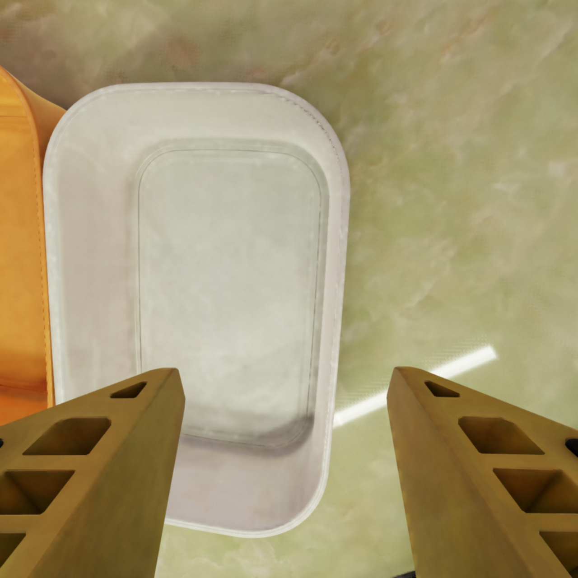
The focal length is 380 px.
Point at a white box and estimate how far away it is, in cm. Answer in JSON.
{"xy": [214, 262], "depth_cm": 26.0}
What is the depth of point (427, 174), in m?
0.232
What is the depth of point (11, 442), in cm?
6.2
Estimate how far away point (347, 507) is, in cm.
27.9
